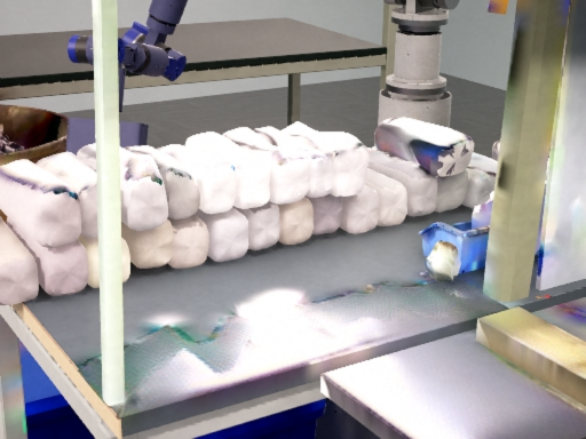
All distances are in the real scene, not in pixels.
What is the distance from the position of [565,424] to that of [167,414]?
0.431 meters

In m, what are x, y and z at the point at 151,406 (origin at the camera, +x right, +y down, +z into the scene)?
(-0.154, 0.204, 1.084)

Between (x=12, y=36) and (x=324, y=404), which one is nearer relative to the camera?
(x=324, y=404)

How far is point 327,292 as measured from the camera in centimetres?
138.0

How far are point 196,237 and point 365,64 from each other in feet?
6.774

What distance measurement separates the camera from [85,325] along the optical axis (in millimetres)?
1271

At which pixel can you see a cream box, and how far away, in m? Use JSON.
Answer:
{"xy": [506, 333], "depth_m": 1.199}

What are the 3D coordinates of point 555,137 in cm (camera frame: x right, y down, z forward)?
(34.9, -10.9, 131.8)

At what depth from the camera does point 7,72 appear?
2907 millimetres

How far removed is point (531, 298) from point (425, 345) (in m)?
0.220

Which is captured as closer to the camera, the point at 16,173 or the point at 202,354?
the point at 202,354

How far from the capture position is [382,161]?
1.718 meters

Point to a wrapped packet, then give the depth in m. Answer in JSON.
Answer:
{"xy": [348, 177], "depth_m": 1.533}

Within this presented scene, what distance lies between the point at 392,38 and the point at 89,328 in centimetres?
234.8

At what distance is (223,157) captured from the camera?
1.505 meters

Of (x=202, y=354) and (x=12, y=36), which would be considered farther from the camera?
(x=12, y=36)

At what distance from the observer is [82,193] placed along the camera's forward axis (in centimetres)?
132.2

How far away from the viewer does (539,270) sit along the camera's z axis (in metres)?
1.386

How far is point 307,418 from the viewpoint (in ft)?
6.258
